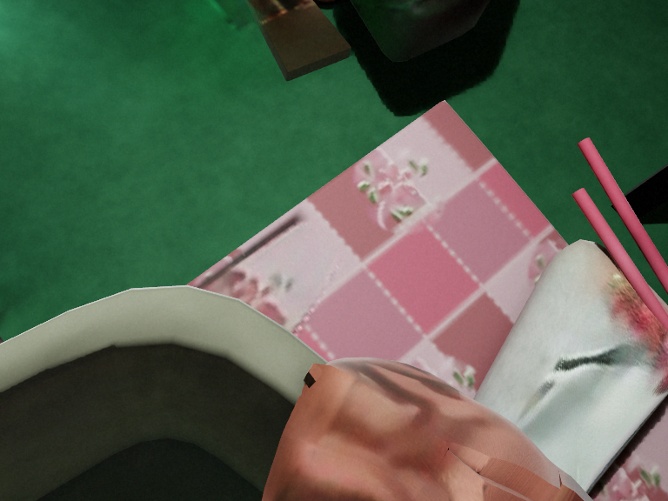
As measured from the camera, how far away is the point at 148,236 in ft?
4.12

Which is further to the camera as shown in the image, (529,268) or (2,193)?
(2,193)

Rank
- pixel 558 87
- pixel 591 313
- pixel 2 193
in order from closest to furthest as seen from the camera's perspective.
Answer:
pixel 591 313 < pixel 2 193 < pixel 558 87

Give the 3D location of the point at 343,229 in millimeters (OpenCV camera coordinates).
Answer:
(8, -19, 539)

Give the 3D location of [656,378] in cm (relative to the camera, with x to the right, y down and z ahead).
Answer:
(24.9, 9.9, 47.0)

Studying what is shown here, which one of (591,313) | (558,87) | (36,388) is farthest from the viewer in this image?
(558,87)

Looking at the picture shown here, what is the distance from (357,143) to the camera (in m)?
1.39

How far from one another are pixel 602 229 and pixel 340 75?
103.3cm

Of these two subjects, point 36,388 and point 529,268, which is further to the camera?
point 529,268

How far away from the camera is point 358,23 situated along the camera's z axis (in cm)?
150.4

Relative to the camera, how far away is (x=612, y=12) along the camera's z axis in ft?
5.34

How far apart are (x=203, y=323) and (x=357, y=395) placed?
58 mm

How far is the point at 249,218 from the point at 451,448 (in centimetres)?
113.9

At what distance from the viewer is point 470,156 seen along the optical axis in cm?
59.3

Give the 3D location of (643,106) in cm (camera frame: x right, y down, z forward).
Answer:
(78.2, -36.4, 153.6)

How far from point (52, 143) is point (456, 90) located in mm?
929

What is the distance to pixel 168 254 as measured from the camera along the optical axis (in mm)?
1247

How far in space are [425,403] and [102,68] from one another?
136.5 centimetres

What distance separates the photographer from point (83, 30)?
139.4 centimetres

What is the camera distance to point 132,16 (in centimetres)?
142.4

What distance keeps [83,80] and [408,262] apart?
1093mm

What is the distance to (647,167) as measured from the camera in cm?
147.6
